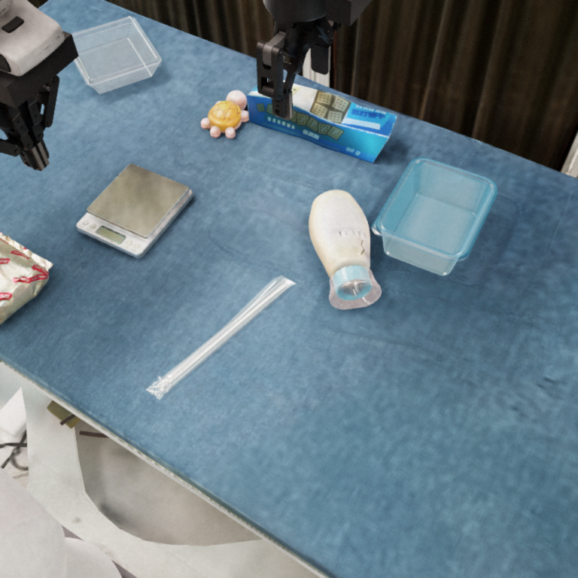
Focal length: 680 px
**Distance of the surface at (485, 349) relative to the turtle toy at (229, 111)? I need it in centimeters.**
48.5

**What distance separates the clear wrapped straw at (161, 388) from the camera? I need it in centimeters.**
73.0

**Guess how far the blue cookie package at (355, 125) is from the lens. I need it in centimeters.**
90.9

**Tell me how far into the scene the kitchen scale at (133, 229) sits, measured from the camera. I need it in centimeters.**
84.9

**The clear plastic box at (107, 51) and the surface at (217, 418): which is further from the camera?**
clear plastic box at (107, 51)

